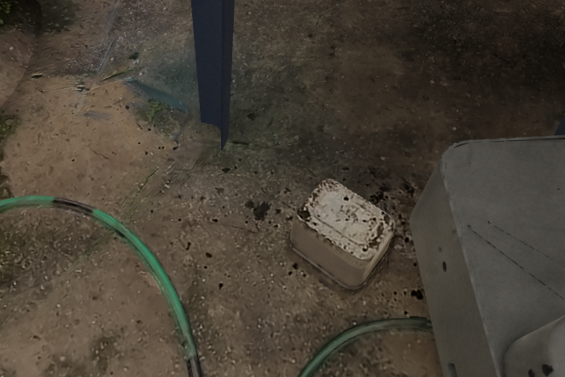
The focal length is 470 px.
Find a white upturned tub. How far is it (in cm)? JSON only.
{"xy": [321, 225], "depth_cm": 77.9}
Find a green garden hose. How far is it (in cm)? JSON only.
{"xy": [177, 308], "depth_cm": 81.7}
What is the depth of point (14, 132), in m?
1.061
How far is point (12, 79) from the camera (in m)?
1.138
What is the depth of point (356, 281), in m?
0.799
